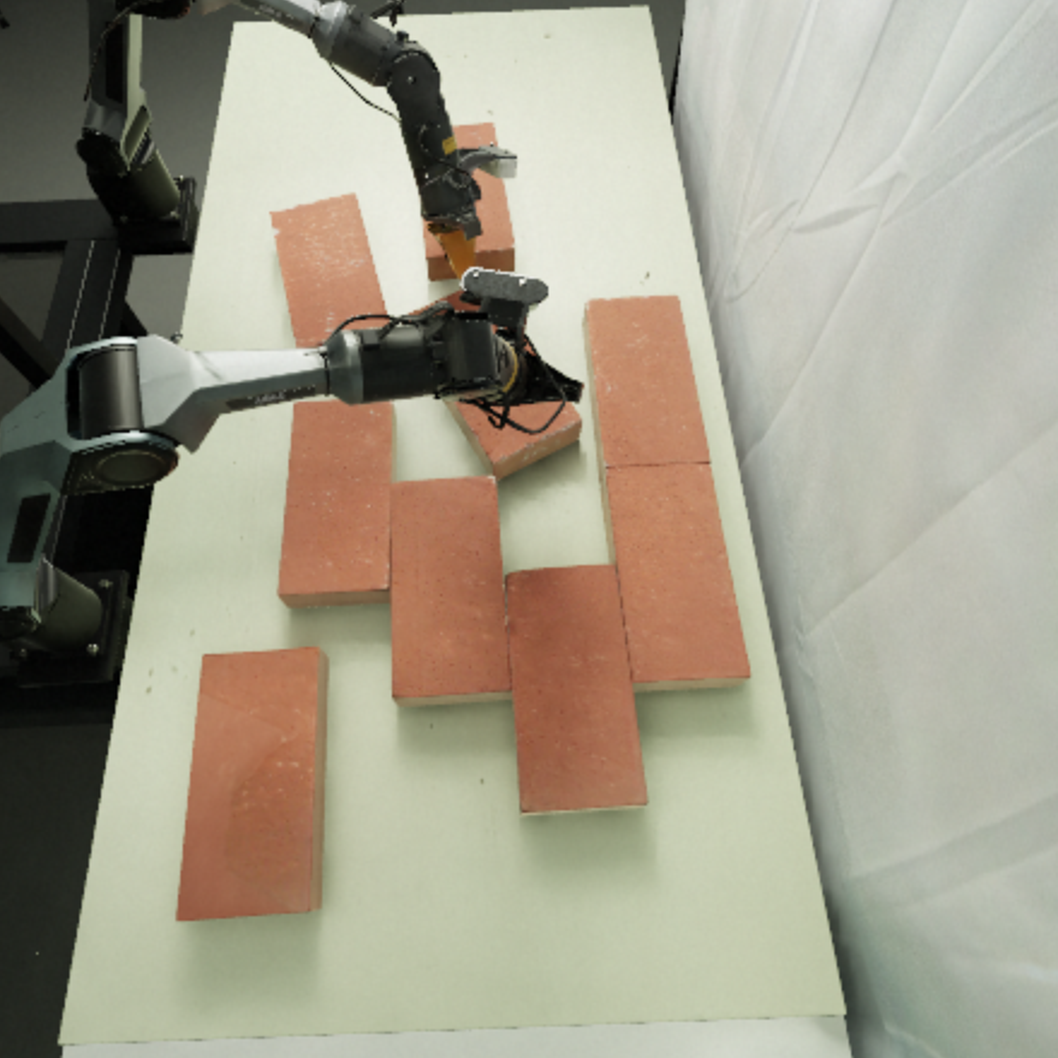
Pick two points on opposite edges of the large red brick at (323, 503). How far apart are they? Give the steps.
True size ≈ 11.5 cm
Edge pixels: (286, 502), (389, 506)
Size in the image = √((389 − 286)² + (506 − 502)²) = 103 px
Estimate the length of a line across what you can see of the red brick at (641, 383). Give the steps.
True size ≈ 12.6 cm
Edge pixels: (589, 392), (694, 375)
Size in the image = √((694 − 589)² + (392 − 375)²) = 106 px
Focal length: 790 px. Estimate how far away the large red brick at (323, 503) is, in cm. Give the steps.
Distance = focal length × true size / size in the image = 790 × 11.5 / 103 = 88.2 cm
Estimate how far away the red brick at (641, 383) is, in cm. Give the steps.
Distance = focal length × true size / size in the image = 790 × 12.6 / 106 = 93.9 cm
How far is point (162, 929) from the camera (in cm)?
73.5
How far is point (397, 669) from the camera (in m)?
0.79
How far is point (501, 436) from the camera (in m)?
0.90
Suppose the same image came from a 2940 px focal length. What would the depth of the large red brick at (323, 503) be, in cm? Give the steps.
Distance = focal length × true size / size in the image = 2940 × 11.5 / 103 = 328.3 cm
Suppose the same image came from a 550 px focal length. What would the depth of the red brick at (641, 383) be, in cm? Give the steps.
Distance = focal length × true size / size in the image = 550 × 12.6 / 106 = 65.4 cm
